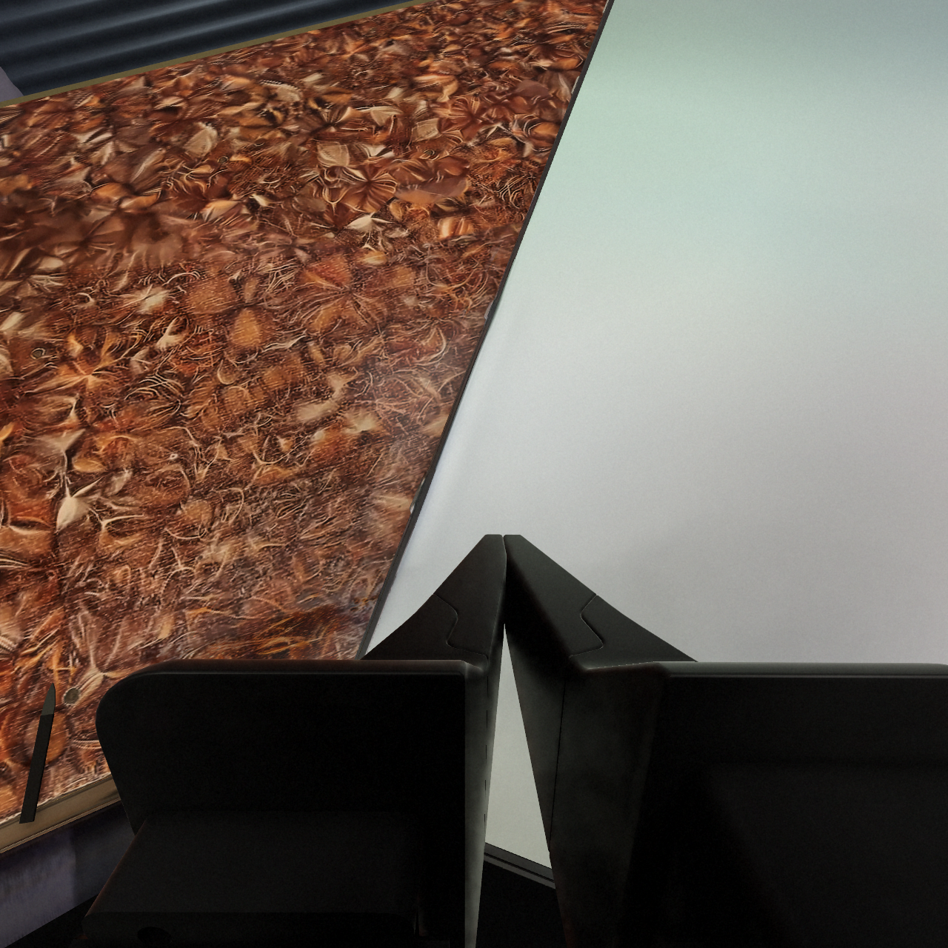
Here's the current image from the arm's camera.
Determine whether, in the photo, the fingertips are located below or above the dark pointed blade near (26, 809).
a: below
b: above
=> b: above
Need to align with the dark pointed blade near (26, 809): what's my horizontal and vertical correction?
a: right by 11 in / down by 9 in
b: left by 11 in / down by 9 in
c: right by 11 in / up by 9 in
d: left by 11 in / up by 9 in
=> b: left by 11 in / down by 9 in
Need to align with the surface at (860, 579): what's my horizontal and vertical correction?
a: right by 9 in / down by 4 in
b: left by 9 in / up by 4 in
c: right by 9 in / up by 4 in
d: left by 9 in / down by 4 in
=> a: right by 9 in / down by 4 in
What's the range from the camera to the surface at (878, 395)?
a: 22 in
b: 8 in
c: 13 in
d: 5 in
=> c: 13 in
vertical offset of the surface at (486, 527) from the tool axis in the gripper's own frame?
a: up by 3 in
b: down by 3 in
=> b: down by 3 in
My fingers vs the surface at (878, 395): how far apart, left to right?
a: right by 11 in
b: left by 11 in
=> a: right by 11 in
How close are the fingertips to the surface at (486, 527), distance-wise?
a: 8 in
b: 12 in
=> a: 8 in
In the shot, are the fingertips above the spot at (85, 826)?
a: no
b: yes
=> b: yes
